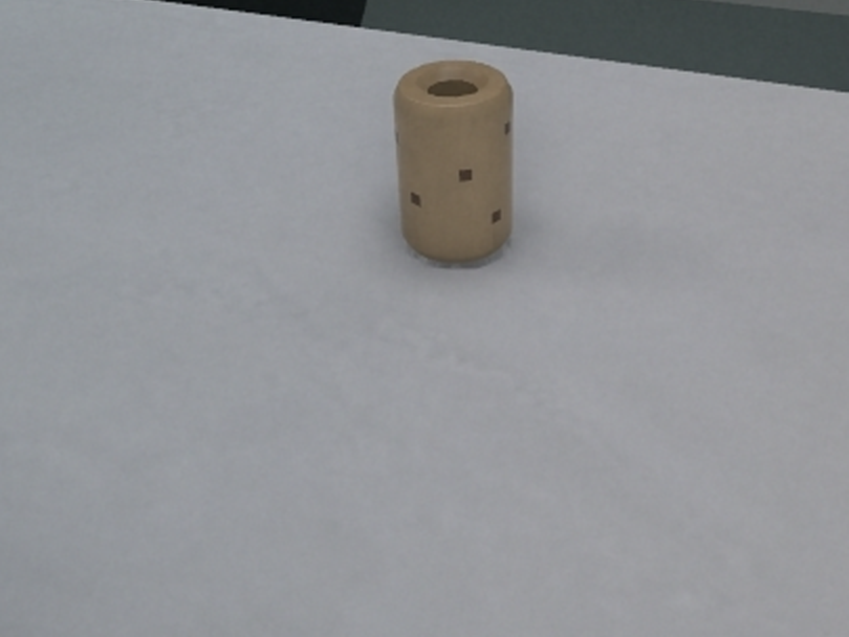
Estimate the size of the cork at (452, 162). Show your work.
Real size ≈ 2.9 cm
Edge pixels: (452, 60), (452, 264)
Apparent size = 264 - 60 = 204 px
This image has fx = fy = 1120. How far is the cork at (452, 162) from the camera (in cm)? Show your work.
Distance = focal length * real size / apparent size = 1120 * 2.9 / 204 = 15.9 cm
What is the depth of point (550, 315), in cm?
15.3
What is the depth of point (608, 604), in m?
0.11
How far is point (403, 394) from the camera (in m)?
0.14
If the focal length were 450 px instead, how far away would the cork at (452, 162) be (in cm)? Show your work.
Distance = focal length * real size / apparent size = 450 * 2.9 / 204 = 6.4 cm
